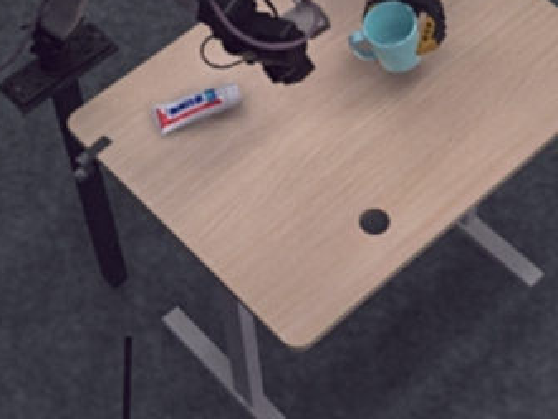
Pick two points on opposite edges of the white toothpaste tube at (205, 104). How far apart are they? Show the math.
Real size ≈ 15.3 cm
Edge pixels: (155, 121), (239, 93)
Apparent size = √((239 - 155)² + (121 - 93)²) = 89 px
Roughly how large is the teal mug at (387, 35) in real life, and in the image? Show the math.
Real size ≈ 12.1 cm
Edge pixels: (365, 17), (418, 61)
Apparent size = √((418 - 365)² + (61 - 17)²) = 69 px
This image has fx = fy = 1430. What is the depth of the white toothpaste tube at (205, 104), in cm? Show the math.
Depth = focal length × real size / apparent size = 1430 × 15.3 / 89 = 245.8 cm
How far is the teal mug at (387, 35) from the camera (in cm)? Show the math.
Depth = focal length × real size / apparent size = 1430 × 12.1 / 69 = 250.8 cm
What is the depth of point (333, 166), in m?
2.399
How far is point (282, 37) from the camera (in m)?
2.125
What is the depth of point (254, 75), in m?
2.532
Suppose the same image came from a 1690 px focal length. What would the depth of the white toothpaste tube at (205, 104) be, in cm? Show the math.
Depth = focal length × real size / apparent size = 1690 × 15.3 / 89 = 290.5 cm
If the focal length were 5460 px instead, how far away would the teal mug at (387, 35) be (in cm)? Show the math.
Depth = focal length × real size / apparent size = 5460 × 12.1 / 69 = 957.5 cm
